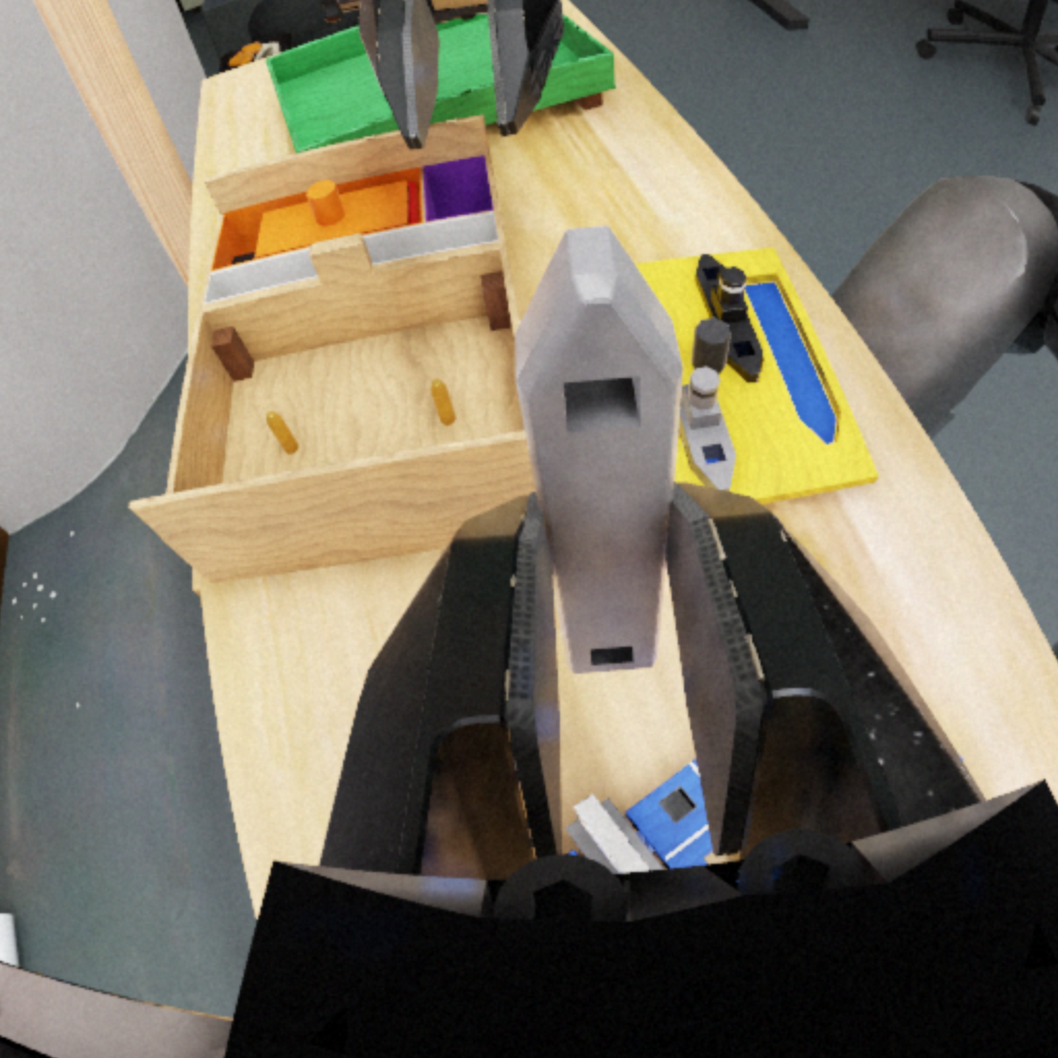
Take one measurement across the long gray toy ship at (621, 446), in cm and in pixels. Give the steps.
Actual span ≈ 1.6 cm
Opposite edges: (529, 455), (677, 442)
Span in the image = sqrt((677 - 529)^2 + (455 - 442)^2) = 149 px
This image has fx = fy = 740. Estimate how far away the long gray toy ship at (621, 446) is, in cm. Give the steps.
Depth = focal length * actual span / span in the image = 740 * 1.6 / 149 = 7.9 cm
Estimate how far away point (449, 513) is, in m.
0.244
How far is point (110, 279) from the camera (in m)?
1.031
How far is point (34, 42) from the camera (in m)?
0.732
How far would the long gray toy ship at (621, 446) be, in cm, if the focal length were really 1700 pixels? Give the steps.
Depth = focal length * actual span / span in the image = 1700 * 1.6 / 149 = 18.3 cm
